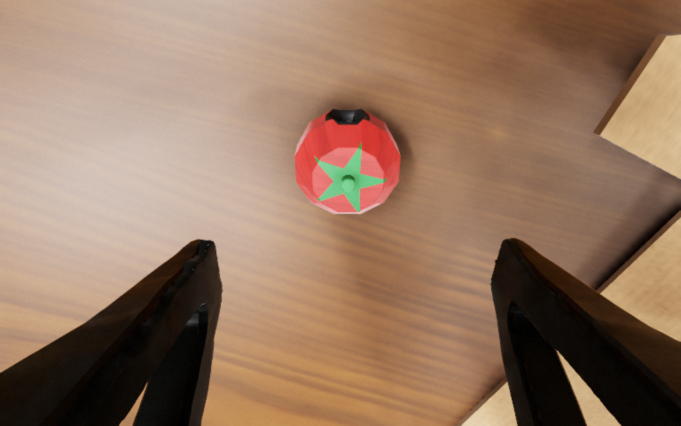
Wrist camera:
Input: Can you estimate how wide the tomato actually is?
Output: 33 mm
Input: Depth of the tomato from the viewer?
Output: 139 mm
